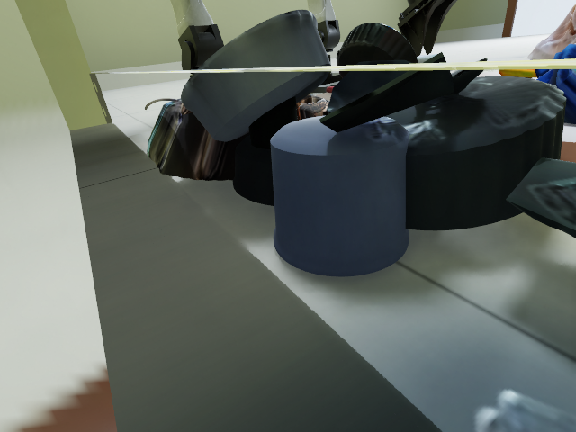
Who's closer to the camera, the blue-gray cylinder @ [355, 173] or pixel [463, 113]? blue-gray cylinder @ [355, 173]
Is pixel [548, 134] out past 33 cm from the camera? No.
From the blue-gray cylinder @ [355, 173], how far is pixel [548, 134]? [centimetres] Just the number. 11.0
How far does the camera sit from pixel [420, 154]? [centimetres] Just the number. 17.9
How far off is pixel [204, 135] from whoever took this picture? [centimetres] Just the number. 30.5
